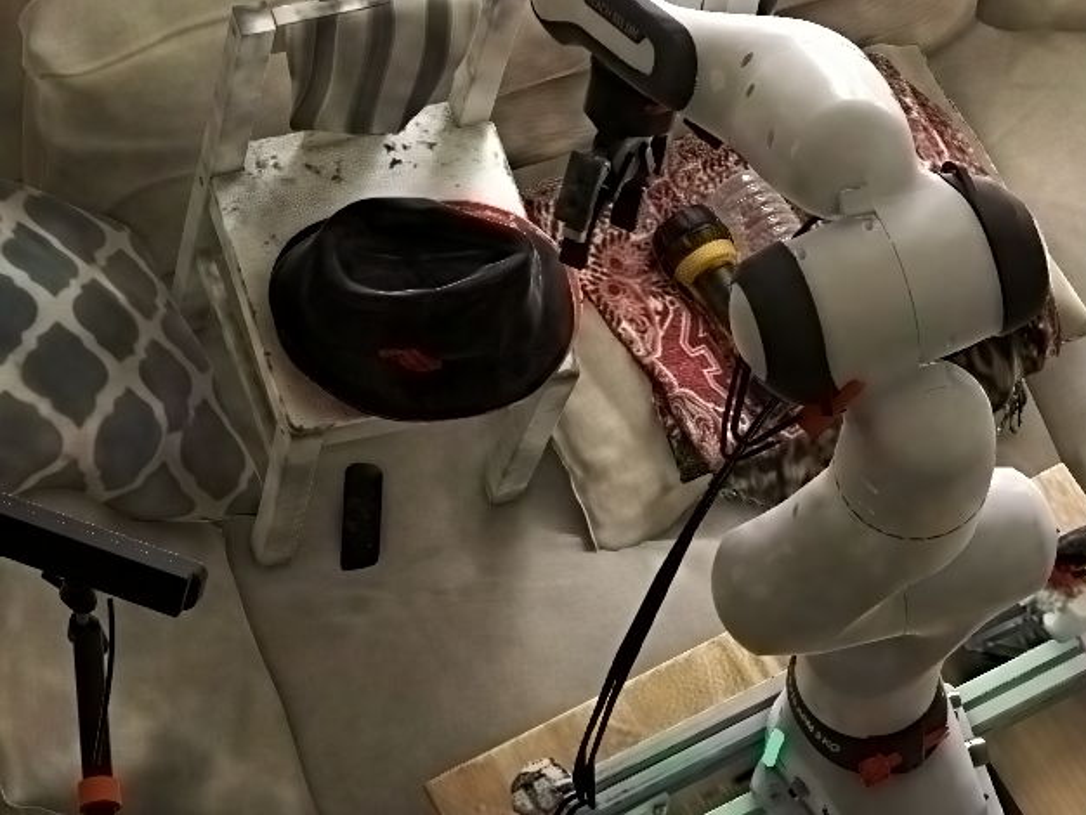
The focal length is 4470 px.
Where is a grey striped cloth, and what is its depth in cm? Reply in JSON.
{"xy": [342, 96], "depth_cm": 380.4}
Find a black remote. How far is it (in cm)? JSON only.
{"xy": [363, 512], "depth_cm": 406.5}
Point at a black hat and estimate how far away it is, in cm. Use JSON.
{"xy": [503, 283], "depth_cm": 376.1}
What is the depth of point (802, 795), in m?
3.48
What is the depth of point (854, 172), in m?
2.98
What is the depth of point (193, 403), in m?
3.97
